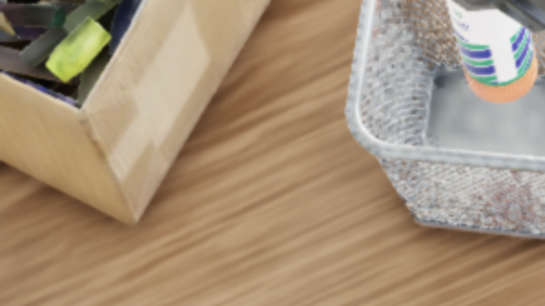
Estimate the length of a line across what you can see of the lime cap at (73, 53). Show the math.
True span: about 2.6 cm
Opposite edges: (54, 73), (100, 27)
Apparent span = sqrt((100 - 54)^2 + (73 - 27)^2) = 65 px
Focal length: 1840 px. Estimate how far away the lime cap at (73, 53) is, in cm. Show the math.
Distance = focal length * true span / apparent span = 1840 * 2.6 / 65 = 73.6 cm
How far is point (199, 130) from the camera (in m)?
0.765
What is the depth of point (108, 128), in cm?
67.8
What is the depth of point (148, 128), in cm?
71.6
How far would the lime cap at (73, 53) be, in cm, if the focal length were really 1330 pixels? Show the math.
Distance = focal length * true span / apparent span = 1330 * 2.6 / 65 = 53.2 cm
